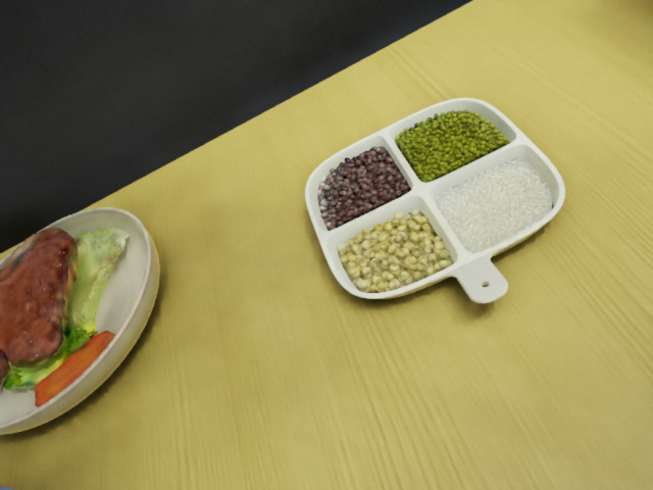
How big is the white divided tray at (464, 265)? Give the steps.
Physical span ≈ 16.5 cm
Edge pixels: (330, 268), (548, 159)
Span in the image = √((548 - 330)² + (268 - 159)²) = 244 px
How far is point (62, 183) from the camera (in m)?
0.593
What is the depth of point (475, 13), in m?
0.502
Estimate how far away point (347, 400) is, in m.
0.303
